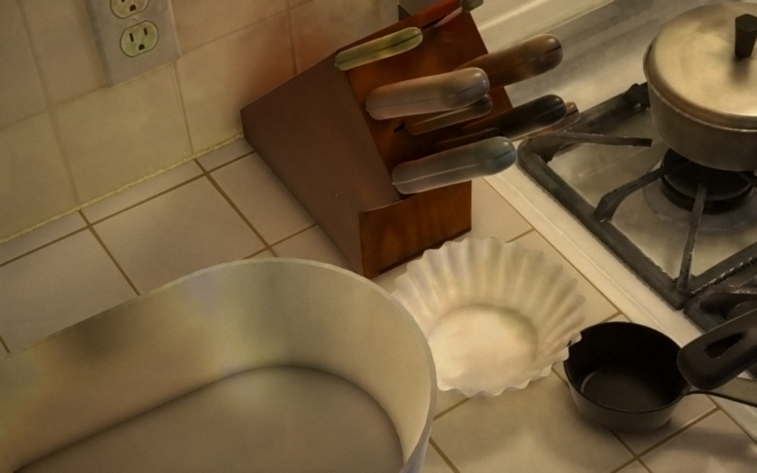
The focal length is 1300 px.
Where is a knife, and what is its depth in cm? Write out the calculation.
Position in the image: (554, 110)
Endpoints: (508, 109), (518, 137)
Span in pixels = √((518 - 508)² + (137 - 109)²) = 30 px
True span ≈ 2.0 cm
Distance = focal length × true span / span in pixels = 1300 × 2.0 / 30 = 86.7 cm
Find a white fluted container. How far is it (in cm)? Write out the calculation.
Position in the image: (506, 318)
Endpoints: (460, 242), (531, 381)
Span in pixels = √((531 - 460)² + (381 - 242)²) = 156 px
True span ≈ 12.3 cm
Distance = focal length × true span / span in pixels = 1300 × 12.3 / 156 = 102.5 cm
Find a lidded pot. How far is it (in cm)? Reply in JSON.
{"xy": [670, 126], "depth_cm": 108.8}
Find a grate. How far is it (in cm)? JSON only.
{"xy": [538, 160], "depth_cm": 114.4}
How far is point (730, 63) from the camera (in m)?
1.074
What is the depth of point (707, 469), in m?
0.909
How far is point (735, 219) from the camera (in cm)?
112.4
